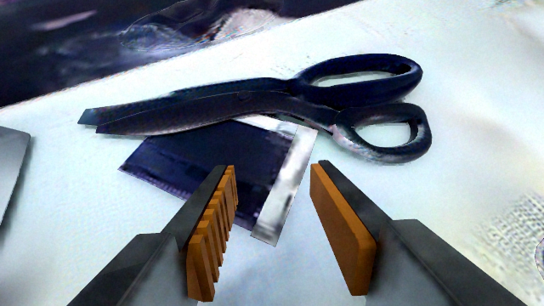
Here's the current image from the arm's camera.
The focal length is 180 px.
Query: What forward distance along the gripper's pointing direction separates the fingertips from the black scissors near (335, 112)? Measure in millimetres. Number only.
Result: 57
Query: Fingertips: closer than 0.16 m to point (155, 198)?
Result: Yes.
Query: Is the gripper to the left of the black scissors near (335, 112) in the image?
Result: Yes.
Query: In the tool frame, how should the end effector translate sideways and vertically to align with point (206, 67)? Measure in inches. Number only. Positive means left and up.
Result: [2.1, 2.1]
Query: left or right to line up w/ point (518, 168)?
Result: right
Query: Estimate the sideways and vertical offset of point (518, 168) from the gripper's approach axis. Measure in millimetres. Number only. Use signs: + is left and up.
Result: [-150, -11]
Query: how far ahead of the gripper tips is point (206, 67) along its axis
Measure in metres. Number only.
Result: 0.111
